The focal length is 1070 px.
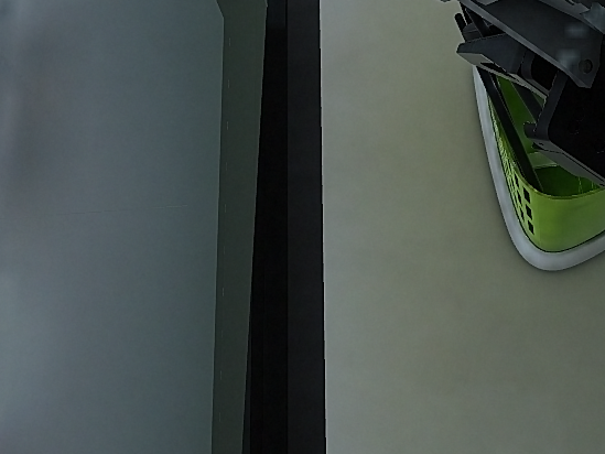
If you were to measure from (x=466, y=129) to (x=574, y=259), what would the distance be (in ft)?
0.446

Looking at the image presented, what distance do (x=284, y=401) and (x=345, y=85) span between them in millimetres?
731

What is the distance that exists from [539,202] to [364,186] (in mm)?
184

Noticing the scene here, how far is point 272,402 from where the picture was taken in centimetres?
151.1

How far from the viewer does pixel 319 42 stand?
1.744m

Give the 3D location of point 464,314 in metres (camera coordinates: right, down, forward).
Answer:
(0.118, 0.064, 0.789)

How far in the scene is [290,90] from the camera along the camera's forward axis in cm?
171.9

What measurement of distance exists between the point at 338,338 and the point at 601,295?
191 mm

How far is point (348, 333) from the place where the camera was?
79.8 cm

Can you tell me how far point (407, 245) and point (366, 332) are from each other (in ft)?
0.243

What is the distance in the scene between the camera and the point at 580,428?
2.450ft

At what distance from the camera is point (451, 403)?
0.767 meters

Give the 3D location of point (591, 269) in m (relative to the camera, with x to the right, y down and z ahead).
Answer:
(0.210, 0.031, 0.787)

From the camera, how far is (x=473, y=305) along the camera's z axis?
0.790m

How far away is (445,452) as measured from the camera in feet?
2.477

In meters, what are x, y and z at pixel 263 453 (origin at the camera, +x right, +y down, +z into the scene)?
(-0.053, 0.309, 1.487)

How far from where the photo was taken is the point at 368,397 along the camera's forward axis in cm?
77.8
